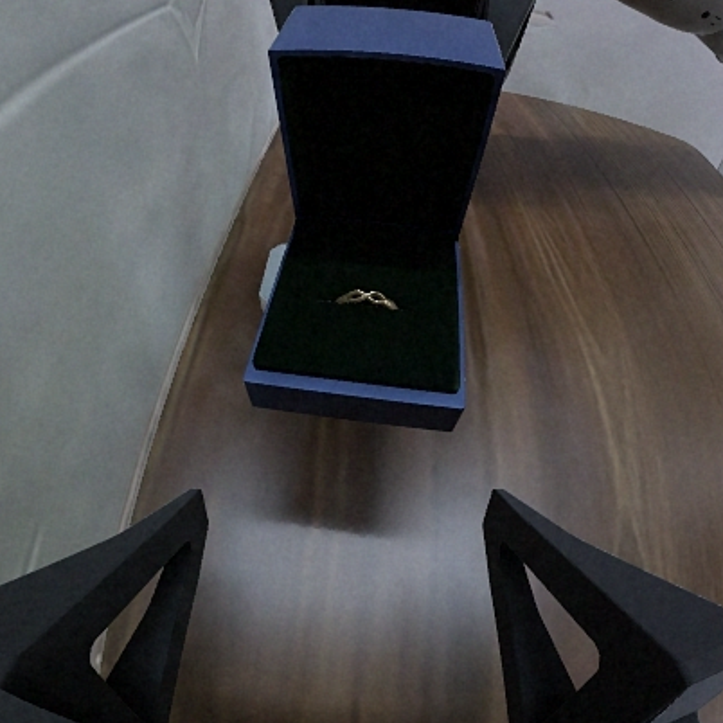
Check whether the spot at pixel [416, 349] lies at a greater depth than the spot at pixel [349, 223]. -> No.
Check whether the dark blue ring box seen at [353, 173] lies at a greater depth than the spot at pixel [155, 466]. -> No.
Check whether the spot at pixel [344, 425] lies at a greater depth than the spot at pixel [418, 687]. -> Yes.
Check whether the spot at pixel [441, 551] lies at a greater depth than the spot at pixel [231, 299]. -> No.
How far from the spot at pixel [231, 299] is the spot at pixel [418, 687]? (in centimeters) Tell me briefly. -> Best guess: 22.0 cm.
